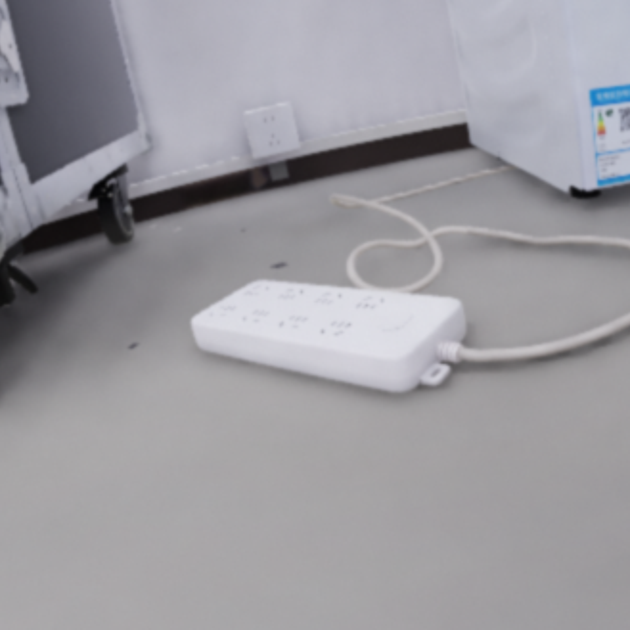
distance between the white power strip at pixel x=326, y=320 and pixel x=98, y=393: 8.2 in
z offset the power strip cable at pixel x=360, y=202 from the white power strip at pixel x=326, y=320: 10.0 in
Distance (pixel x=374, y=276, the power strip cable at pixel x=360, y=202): 5.8 in
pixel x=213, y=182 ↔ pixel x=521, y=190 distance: 23.4 in
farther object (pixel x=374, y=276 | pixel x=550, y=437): pixel x=374, y=276
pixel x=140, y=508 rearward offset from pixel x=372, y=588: 3.5 in
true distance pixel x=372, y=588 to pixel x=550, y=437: 5.3 in
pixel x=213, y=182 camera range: 43.8 in
